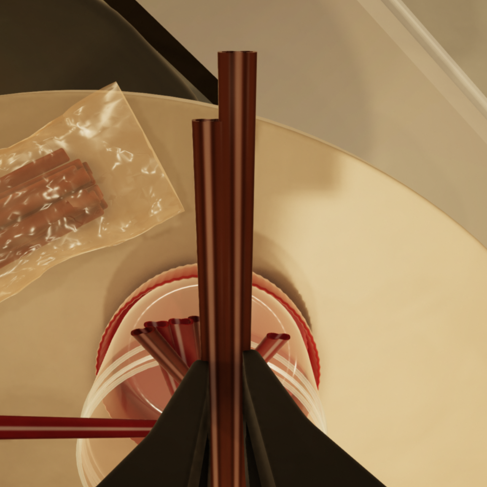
Q1. Tell me the sideways offset of point (143, 81) relative to the end effector.
Options: right 7 cm | left 7 cm
A1. left 7 cm

Q2. Are the gripper and point (162, 352) aligned to within 3 cm?
Options: Yes | No
A2. Yes

Q3. How far should I advance the hand so its fingertips are level with point (159, 355)?
A3. 2 cm

Q4. Distance from the jaw tips to point (162, 352) along the approach axis?
Options: 3 cm | 2 cm
A4. 2 cm

Q5. Need to know: does aligning with point (159, 355) require a leftward move of the jaws?
Options: No | Yes
A5. Yes

Q6. Camera-to-point (143, 81) range?
Options: 69 cm | 101 cm | 46 cm | 150 cm
A6. 46 cm

